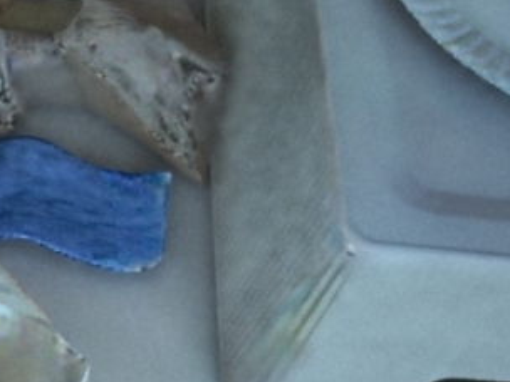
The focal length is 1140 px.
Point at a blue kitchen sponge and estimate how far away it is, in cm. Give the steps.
Location: (24, 170)
Edge pixels: (55, 250), (75, 156)
Apparent size = √((75 - 55)² + (250 - 156)²) = 96 px
True size ≈ 5.7 cm
Depth = focal length · true size / apparent size = 1140 · 5.7 / 96 = 67.7 cm
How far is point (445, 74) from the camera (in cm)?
54.2
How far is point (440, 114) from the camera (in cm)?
53.0
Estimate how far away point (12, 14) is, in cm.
46.8
